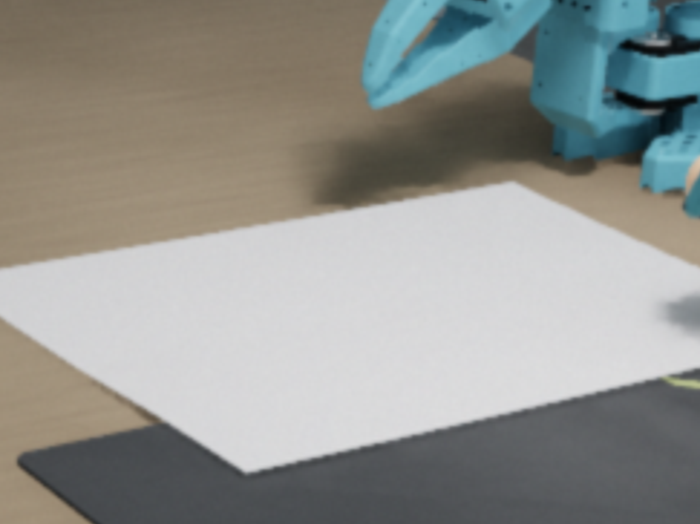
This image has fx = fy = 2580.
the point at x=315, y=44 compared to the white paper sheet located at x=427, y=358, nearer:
The white paper sheet located at x=427, y=358.
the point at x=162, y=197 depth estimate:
115.4 centimetres.
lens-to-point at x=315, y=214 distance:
114.8 centimetres.
